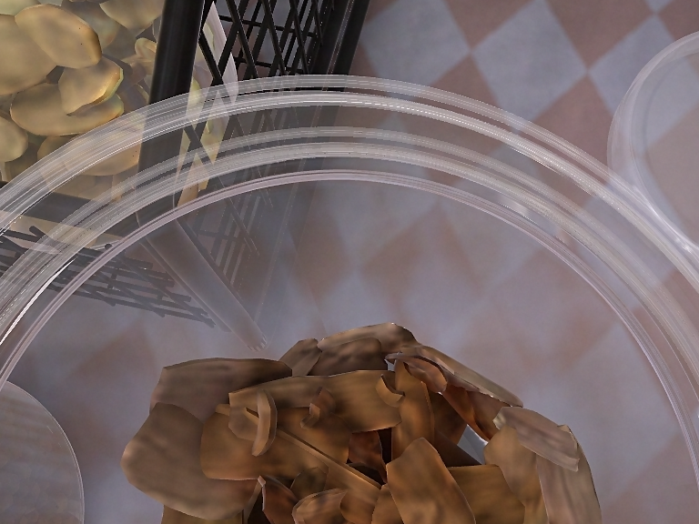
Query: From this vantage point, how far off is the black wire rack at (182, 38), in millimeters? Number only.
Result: 103
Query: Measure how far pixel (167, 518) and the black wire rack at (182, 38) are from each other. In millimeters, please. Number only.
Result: 89
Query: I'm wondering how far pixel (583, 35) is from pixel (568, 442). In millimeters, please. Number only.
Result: 158
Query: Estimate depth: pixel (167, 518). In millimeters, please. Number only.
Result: 136
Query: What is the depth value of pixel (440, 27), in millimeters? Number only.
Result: 230
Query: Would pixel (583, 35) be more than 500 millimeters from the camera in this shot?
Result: No.
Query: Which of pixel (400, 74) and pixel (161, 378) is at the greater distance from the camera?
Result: pixel (400, 74)
